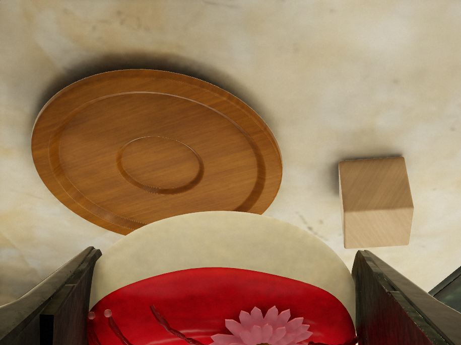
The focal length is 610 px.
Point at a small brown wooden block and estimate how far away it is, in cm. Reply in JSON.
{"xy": [371, 199], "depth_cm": 26.1}
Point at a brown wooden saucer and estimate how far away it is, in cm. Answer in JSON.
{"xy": [121, 143], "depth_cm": 25.5}
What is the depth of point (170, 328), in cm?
12.3
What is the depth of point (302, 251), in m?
0.130
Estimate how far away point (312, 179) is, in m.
0.289
